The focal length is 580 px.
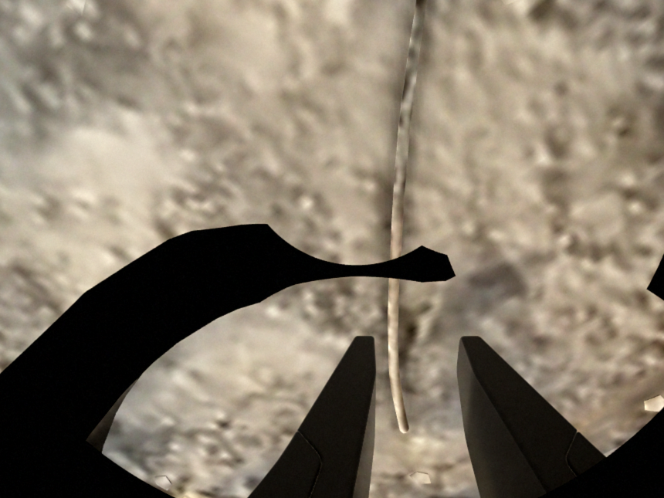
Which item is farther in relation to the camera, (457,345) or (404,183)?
(457,345)

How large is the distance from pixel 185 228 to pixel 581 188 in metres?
0.113

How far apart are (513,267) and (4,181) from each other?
0.482 ft

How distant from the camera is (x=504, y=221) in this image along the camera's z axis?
164 mm

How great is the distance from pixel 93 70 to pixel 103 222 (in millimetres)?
43

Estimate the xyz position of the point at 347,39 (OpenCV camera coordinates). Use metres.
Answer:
(0.004, -0.051, 0.141)

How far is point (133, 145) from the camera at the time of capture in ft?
0.513

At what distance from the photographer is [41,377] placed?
0.019m

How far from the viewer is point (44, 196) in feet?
0.541

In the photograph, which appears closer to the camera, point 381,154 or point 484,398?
point 484,398

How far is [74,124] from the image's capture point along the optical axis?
15.4 centimetres

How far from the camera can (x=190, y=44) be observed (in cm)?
14.3

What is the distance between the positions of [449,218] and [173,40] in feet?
0.285

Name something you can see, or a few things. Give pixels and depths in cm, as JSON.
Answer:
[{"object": "long thin brown twig", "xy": [394, 242], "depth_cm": 16.4}]

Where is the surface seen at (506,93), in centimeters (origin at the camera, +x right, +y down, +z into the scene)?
(4.5, -4.0, 14.6)

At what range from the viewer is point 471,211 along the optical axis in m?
0.163

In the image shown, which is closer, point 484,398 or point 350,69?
point 484,398

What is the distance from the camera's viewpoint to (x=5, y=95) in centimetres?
15.1
